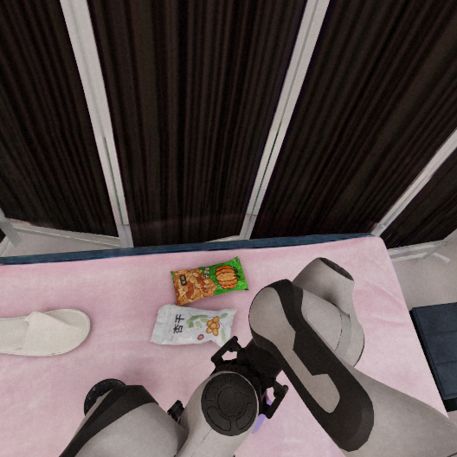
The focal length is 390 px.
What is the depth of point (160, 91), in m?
1.002
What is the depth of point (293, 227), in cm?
164.5
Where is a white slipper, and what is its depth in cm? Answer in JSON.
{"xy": [31, 338], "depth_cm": 91.9}
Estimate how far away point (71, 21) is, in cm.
78.7
